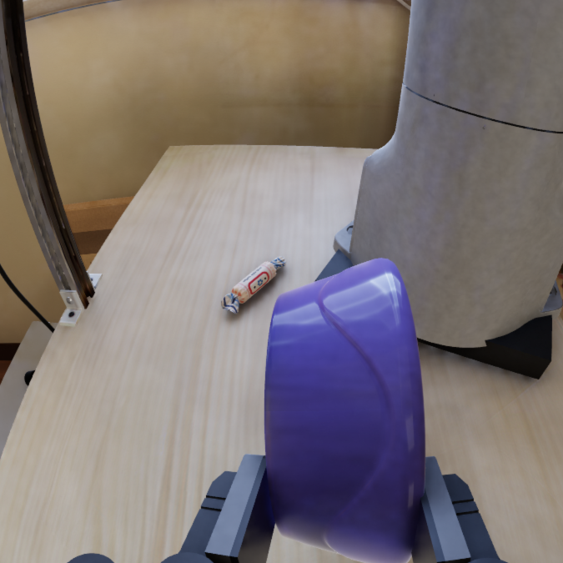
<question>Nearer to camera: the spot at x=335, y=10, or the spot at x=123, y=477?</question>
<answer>spot at x=123, y=477</answer>
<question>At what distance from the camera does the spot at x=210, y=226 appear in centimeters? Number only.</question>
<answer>37.4</answer>
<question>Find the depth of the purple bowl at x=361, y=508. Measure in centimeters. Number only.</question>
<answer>7.8</answer>
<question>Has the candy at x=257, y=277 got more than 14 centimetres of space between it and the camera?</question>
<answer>Yes.</answer>
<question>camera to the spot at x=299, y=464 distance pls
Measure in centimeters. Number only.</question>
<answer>8.5</answer>
